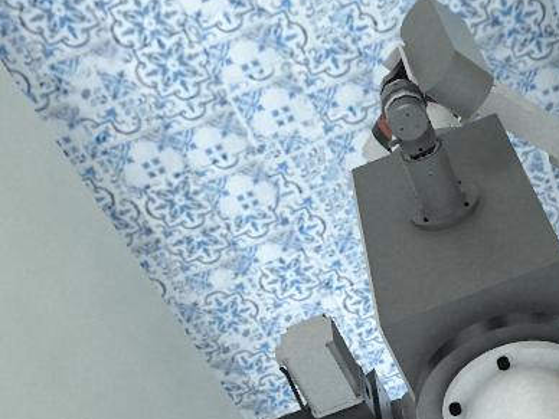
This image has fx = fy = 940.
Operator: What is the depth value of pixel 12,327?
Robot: 0.932 m
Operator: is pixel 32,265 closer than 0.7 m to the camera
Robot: no
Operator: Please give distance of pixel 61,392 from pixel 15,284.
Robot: 0.116 m
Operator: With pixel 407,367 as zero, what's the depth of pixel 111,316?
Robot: 0.381 m
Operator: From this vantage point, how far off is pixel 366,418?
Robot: 0.955 m
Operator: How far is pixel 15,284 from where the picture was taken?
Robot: 0.973 m
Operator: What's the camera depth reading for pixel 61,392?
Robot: 0.967 m
